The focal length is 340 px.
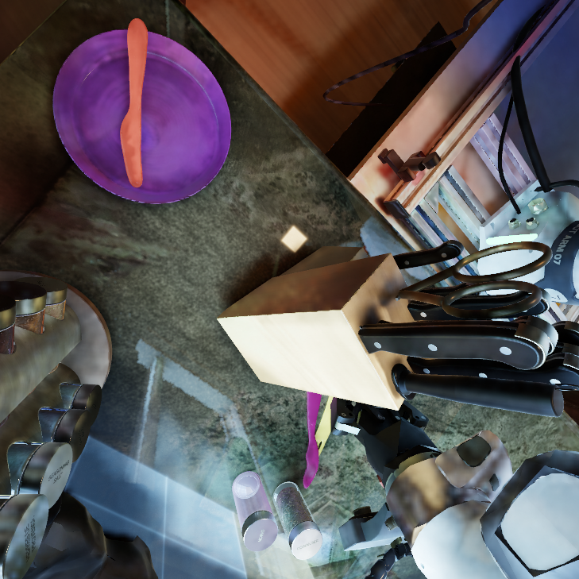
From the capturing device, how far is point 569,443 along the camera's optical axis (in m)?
0.731

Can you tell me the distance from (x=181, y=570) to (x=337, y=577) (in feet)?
0.873

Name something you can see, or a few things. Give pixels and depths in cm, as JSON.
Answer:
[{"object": "wooden knife block", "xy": [298, 311], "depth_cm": 30.5}, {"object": "kitchen shears", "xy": [534, 300], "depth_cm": 21.2}, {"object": "sharpening steel", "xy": [519, 395], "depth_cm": 21.7}]

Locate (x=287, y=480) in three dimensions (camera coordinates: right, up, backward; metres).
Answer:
(-0.004, -0.294, -0.522)

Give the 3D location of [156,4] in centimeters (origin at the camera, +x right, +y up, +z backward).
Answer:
(-15.3, 32.9, -38.4)

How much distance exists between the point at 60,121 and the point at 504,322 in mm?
446

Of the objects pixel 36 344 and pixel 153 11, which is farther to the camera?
pixel 153 11

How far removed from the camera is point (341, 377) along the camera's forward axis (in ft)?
1.057

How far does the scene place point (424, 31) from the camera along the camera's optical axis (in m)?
1.498

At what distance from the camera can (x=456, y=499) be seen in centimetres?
29.5

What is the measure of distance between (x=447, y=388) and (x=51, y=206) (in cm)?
44.1

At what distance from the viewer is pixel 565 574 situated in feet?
0.707

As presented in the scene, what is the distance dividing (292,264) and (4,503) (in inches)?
14.41

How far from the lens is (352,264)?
13.36 inches

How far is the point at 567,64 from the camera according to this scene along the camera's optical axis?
2.138 feet

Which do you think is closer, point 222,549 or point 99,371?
point 99,371

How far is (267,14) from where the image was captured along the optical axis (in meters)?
1.279

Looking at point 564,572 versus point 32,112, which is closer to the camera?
point 564,572
